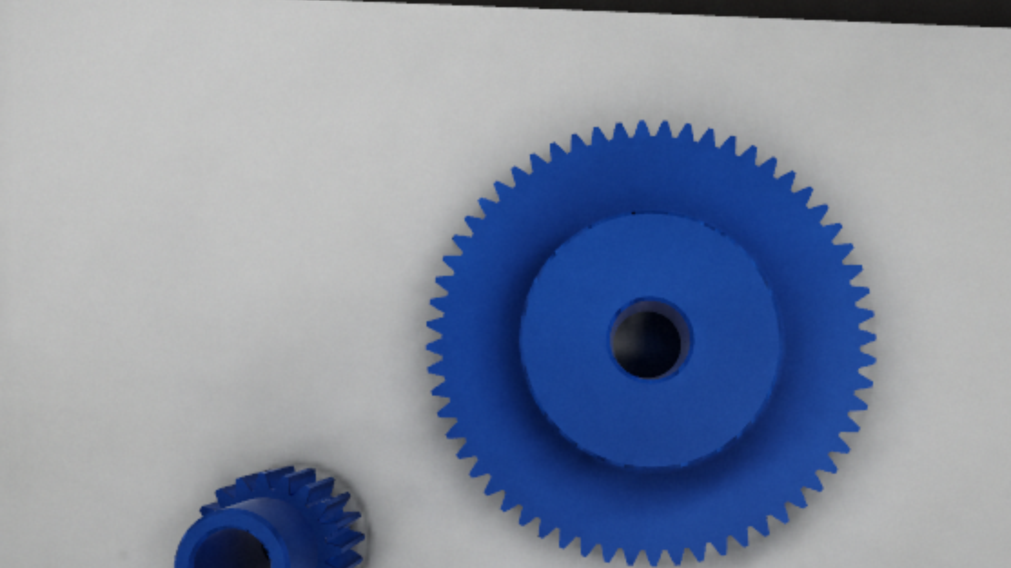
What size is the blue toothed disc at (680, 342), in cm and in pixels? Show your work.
Physical size ≈ 6.1 cm
Opposite edges: (431, 342), (870, 342)
Size in the image = 870 − 431 = 439 px
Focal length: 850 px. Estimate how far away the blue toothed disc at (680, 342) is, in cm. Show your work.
Distance from the camera = focal length × physical size ÷ size in the image = 850 × 6.1 ÷ 439 = 11.8 cm
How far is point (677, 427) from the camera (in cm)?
10.8
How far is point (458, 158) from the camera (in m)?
0.131
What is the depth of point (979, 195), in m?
0.126
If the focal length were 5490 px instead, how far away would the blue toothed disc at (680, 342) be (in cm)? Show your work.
Distance from the camera = focal length × physical size ÷ size in the image = 5490 × 6.1 ÷ 439 = 76.3 cm
